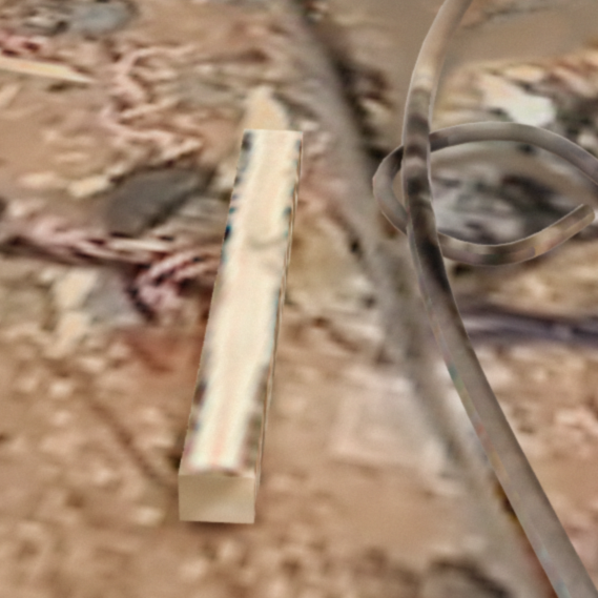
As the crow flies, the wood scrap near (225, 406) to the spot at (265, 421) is 0.5 inches.
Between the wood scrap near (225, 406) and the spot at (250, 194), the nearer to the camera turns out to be the wood scrap near (225, 406).
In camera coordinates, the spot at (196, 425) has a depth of 12.5 inches.
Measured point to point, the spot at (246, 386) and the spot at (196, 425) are 0.6 inches apart.
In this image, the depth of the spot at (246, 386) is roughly 12.9 inches.
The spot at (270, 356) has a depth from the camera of 13.2 inches.
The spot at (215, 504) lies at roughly 12.3 inches from the camera.
